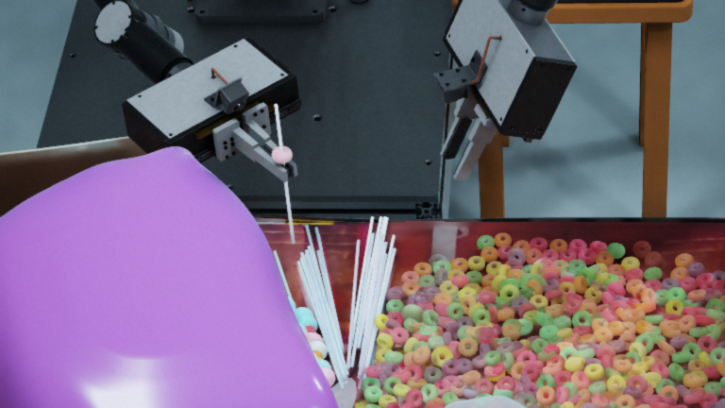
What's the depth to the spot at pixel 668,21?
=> 2.83 meters
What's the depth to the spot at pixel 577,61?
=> 3.45 meters
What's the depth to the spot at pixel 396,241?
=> 2.24 meters
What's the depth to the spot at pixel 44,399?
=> 1.65 meters
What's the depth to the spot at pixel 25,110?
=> 3.45 meters
